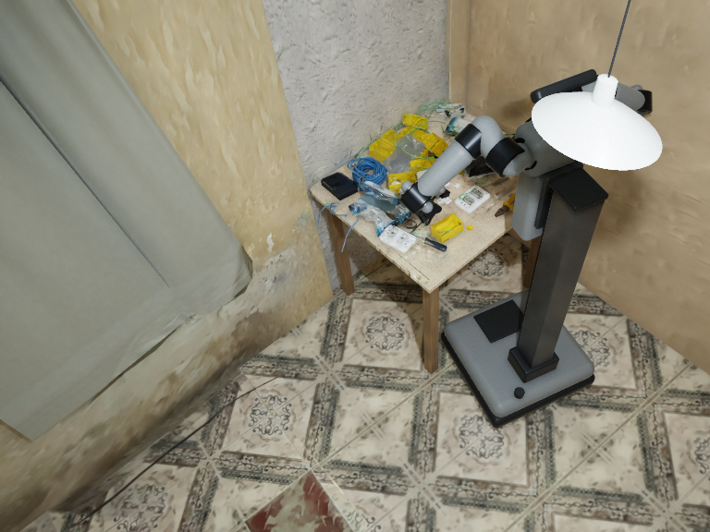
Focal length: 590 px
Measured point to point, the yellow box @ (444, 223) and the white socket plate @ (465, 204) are 0.13 m apart.
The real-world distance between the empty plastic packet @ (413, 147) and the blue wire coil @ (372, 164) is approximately 0.19 m.
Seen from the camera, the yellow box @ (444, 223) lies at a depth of 2.20 m.
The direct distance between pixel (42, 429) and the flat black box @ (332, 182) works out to 1.41 m.
